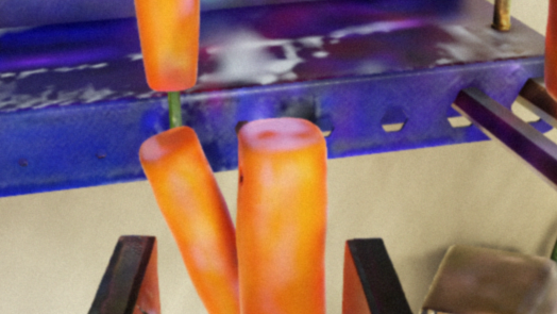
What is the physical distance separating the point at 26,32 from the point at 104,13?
0.028m

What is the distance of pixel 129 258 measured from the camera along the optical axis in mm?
146

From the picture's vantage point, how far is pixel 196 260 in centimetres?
17.9

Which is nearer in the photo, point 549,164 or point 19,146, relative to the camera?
point 549,164

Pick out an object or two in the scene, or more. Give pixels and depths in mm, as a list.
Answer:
- orange handled small tools [204, 241]: 178 mm

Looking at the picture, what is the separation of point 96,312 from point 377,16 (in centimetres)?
17.7

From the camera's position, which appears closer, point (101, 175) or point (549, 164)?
point (549, 164)

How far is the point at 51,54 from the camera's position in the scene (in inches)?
10.09

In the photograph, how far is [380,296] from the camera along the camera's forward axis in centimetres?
13.7

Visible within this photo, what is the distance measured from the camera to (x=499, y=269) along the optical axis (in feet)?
1.096

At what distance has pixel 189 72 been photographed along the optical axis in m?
0.182

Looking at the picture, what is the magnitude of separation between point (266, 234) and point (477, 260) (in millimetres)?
204

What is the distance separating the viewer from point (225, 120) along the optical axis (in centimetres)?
22.8

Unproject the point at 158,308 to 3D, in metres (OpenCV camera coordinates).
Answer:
(-0.024, 0.030, 0.160)

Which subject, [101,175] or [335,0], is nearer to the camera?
[101,175]

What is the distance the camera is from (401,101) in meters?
0.236

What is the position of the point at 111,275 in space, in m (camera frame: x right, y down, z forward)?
(-0.029, 0.021, 0.142)

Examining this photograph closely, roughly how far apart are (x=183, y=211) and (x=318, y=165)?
34 mm
